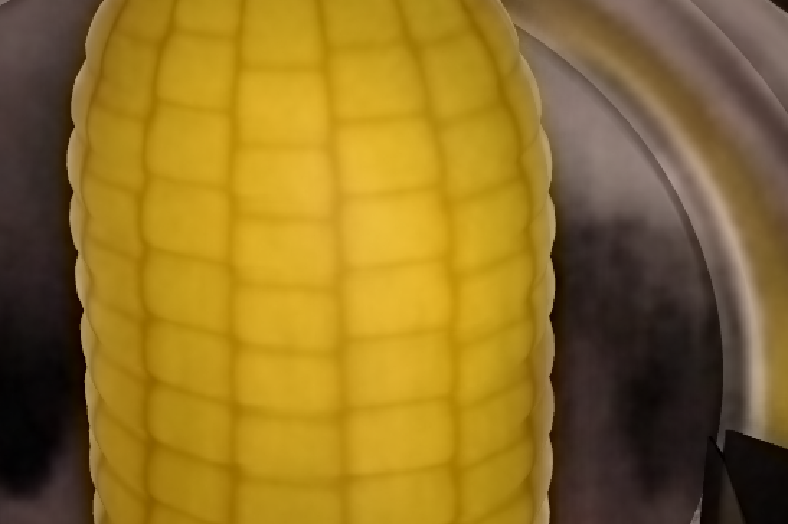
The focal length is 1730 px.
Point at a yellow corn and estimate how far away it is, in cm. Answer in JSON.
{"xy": [300, 35], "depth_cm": 9.6}
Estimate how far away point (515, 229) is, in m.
0.104
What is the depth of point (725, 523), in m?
0.117
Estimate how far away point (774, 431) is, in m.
0.140
